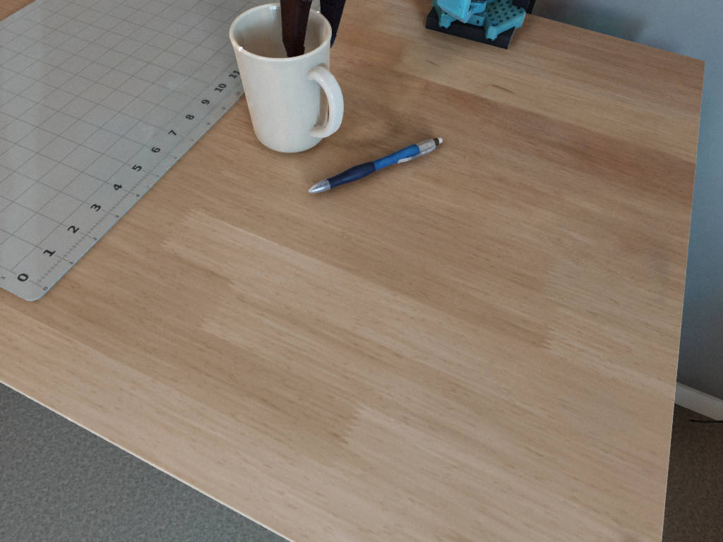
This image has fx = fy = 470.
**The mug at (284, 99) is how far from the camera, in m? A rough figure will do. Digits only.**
0.38

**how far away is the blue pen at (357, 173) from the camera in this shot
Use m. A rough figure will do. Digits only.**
0.41

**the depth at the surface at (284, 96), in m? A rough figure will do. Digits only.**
0.38

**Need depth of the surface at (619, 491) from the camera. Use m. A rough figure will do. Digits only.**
0.29

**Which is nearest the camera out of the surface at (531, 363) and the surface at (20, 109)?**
surface at (531, 363)

